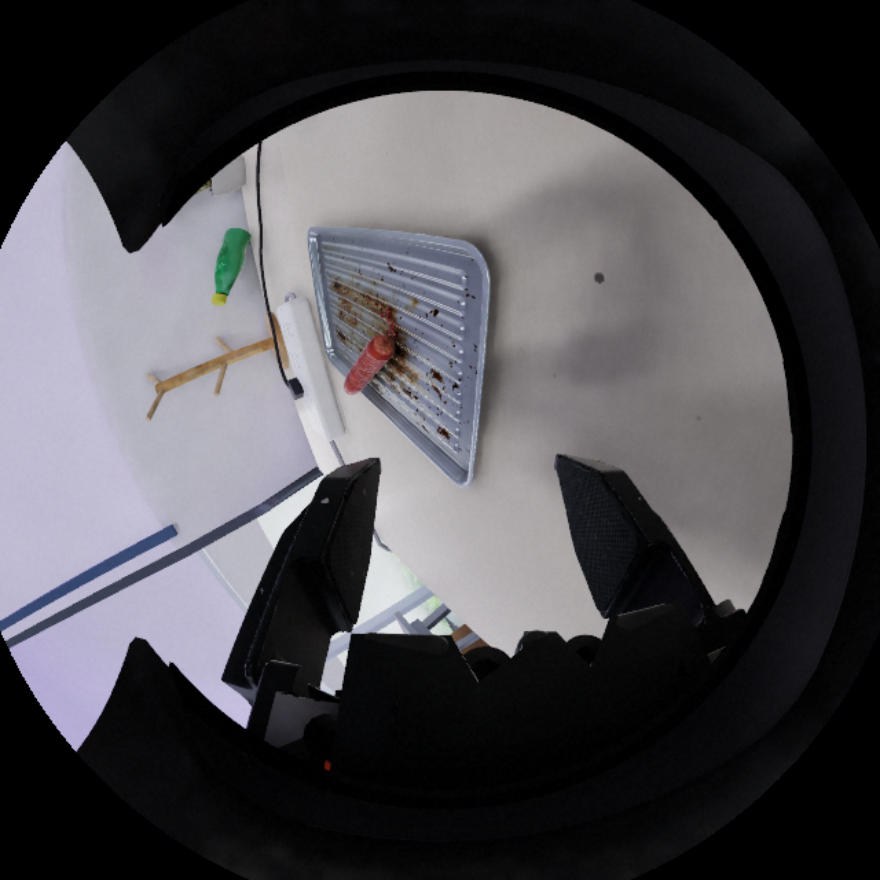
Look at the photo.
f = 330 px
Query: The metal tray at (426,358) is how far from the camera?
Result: About 6.9 in.
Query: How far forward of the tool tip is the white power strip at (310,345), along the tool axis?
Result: About 9.9 in.
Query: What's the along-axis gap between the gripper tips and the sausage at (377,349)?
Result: About 3.9 in.
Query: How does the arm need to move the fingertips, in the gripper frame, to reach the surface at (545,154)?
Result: 1.0 in to the right, 4.0 in up and 0.8 in forward.
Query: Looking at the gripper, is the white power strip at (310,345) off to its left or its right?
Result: Left.
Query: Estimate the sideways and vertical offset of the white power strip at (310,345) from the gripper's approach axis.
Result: 6.0 in to the left and 0.6 in down.
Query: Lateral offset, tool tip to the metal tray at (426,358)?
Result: 0.7 in to the left.
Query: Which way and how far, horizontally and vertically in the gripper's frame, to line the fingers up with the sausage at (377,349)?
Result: 1.8 in to the left and 0.5 in up.
